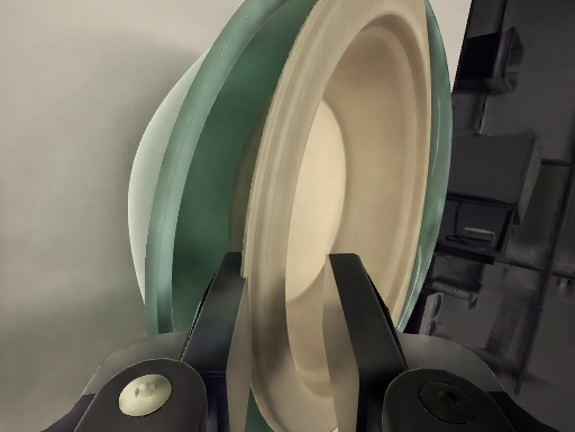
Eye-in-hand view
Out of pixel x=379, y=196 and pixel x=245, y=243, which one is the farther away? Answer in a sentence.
Pixel x=379, y=196 sits farther back.

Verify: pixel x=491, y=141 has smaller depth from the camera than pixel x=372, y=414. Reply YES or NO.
NO

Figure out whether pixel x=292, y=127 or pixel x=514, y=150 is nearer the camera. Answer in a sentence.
I'd say pixel x=292, y=127.

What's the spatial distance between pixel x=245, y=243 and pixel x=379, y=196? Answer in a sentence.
I get 13.7 centimetres.

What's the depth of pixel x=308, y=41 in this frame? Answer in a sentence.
It's roughly 6.6 centimetres from the lens.

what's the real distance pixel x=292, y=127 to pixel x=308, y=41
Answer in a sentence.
The distance is about 1.8 centimetres.

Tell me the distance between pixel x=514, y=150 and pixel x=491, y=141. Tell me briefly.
Close to 11.2 centimetres.

